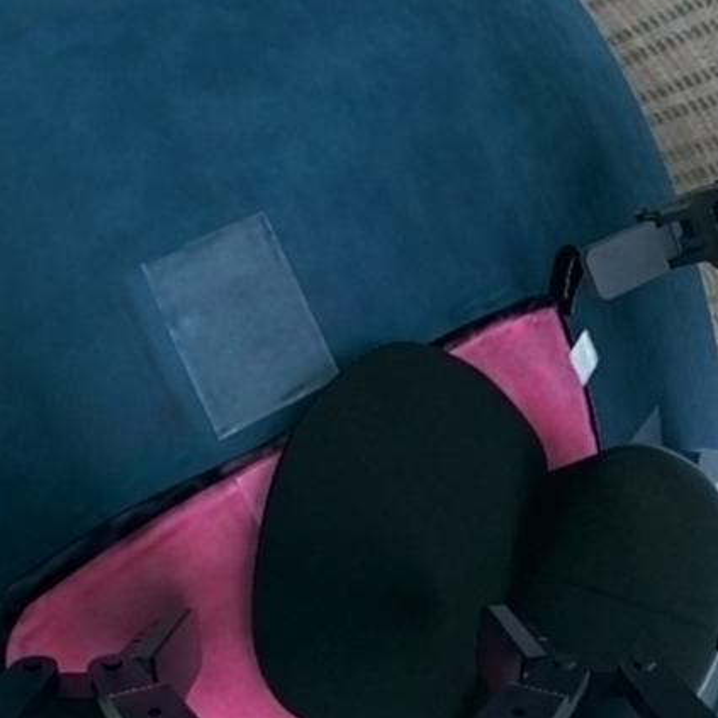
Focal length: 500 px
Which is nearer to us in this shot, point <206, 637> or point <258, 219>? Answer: Point <206, 637> is closer to the camera.
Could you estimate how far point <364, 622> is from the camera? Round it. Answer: Looks like 14 cm.
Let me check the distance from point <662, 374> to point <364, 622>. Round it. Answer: Around 28 cm.
